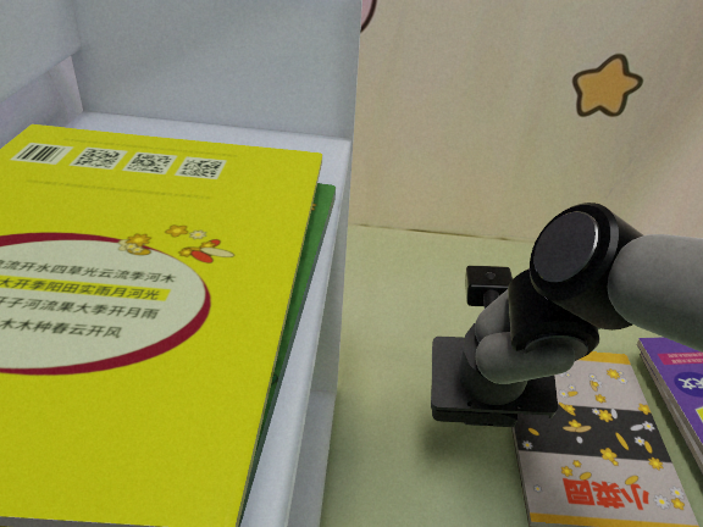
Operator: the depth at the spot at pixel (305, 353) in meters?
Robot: ~0.248 metres
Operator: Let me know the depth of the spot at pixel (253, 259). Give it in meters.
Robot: ~0.250 metres
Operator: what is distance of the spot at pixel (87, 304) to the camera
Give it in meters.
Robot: ~0.222 metres
